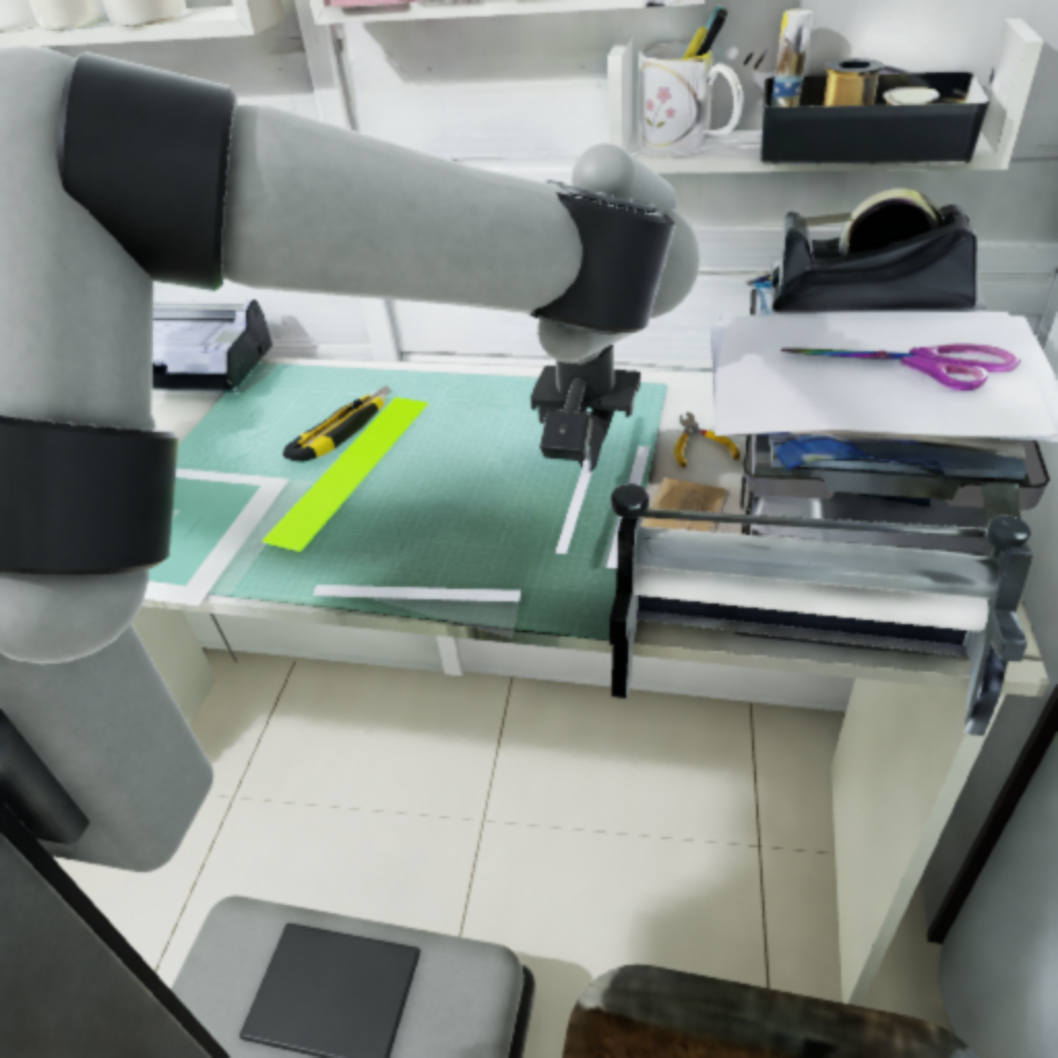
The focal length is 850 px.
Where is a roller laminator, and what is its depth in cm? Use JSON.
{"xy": [687, 579], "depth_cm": 72.3}
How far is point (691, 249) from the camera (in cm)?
51.0
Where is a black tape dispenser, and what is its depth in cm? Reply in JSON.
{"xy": [941, 279], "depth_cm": 86.0}
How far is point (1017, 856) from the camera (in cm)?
98.5
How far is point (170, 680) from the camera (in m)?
1.638
